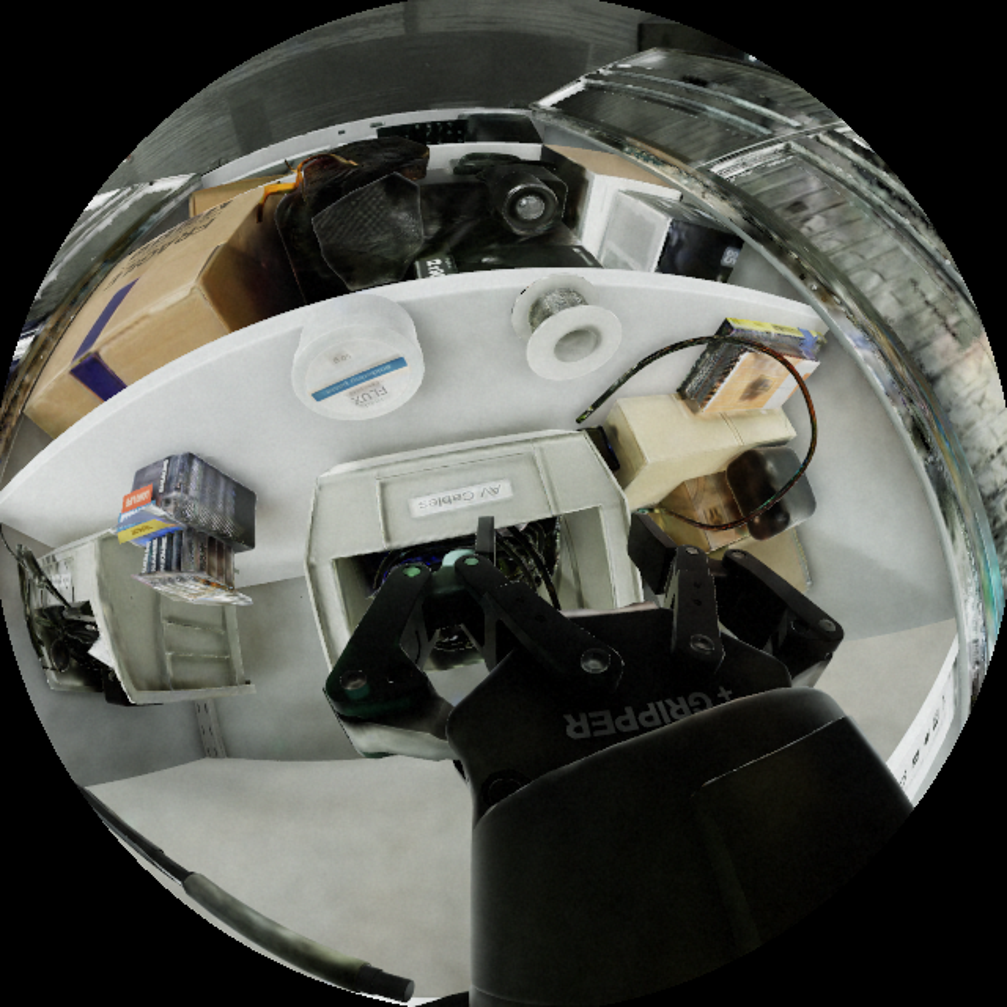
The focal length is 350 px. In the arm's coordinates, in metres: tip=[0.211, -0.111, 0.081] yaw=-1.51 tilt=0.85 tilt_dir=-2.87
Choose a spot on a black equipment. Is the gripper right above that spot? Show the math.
Black equipment: at (510, 200)
Where the gripper would land: (504, 361)
Gap right in the image ≈ 0.068 m
Gap up in the image ≈ 0.016 m
Image right, in the arm's axes = (cos(yaw), sin(yaw)) = (cos(-1.51), sin(-1.51)) = (0.061, -0.998)
Image up, in the arm's axes = (-sin(yaw), cos(yaw)) = (0.998, 0.061)
Move = gap right × image right + gap up × image up = 0.068 × (0.061, -0.998) + 0.016 × (0.998, 0.061) = (0.020, -0.067) m
Target = tip + move = (0.211, -0.111) + (0.020, -0.067) = (0.231, -0.178) m
Length of the move = √(0.020² + (-0.067)²) = 0.070 m
Lined up (within 0.02 m)? 0.070 ≥ 0.02, so no
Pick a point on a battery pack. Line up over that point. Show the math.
Battery pack: at (197, 497)
Where the gripper would land: (504, 361)
Gap right in the image ≈ -0.224 m
Gap up in the image ≈ -0.009 m
Image right, in the arm's axes = (cos(yaw), sin(yaw)) = (cos(-1.51), sin(-1.51)) = (0.061, -0.998)
Image up, in the arm's axes = (-sin(yaw), cos(yaw)) = (0.998, 0.061)
Move = gap right × image right + gap up × image up = -0.224 × (0.061, -0.998) + (-0.009) × (0.998, 0.061) = (-0.023, 0.223) m
Target = tip + move = (0.211, -0.111) + (-0.023, 0.223) = (0.188, 0.112) m
Length of the move = √((-0.023)² + 0.223²) = 0.224 m
Lined up before the move (within 0.02 m)? 0.224 ≥ 0.02, so no
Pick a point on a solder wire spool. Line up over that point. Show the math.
Solder wire spool: at (567, 306)
Where the gripper would land: (504, 361)
Gap right in the image ≈ 0.024 m
Gap up in the image ≈ 0.055 m
Image right, in the arm's axes = (cos(yaw), sin(yaw)) = (cos(-1.51), sin(-1.51)) = (0.061, -0.998)
Image up, in the arm's axes = (-sin(yaw), cos(yaw)) = (0.998, 0.061)
Move = gap right × image right + gap up × image up = 0.024 × (0.061, -0.998) + 0.055 × (0.998, 0.061) = (0.056, -0.021) m
Target = tip + move = (0.211, -0.111) + (0.056, -0.021) = (0.267, -0.132) m
Length of the move = √(0.056² + (-0.021)²) = 0.060 m
Lined up before the move (within 0.02 m)? 0.060 ≥ 0.02, so no
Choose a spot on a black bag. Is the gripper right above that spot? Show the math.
Black bag: at (343, 216)
Where the gripper would land: (504, 361)
Gap right in the image ≈ -0.101 m
Gap up in the image ≈ 0.043 m
Image right, in the arm's axes = (cos(yaw), sin(yaw)) = (cos(-1.51), sin(-1.51)) = (0.061, -0.998)
Image up, in the arm's axes = (-sin(yaw), cos(yaw)) = (0.998, 0.061)
Move = gap right × image right + gap up × image up = -0.101 × (0.061, -0.998) + 0.043 × (0.998, 0.061) = (0.037, 0.103) m
Target = tip + move = (0.211, -0.111) + (0.037, 0.103) = (0.248, -0.008) m
Length of the move = √(0.037² + 0.103²) = 0.109 m
Lined up (within 0.02 m)? 0.109 ≥ 0.02, so no
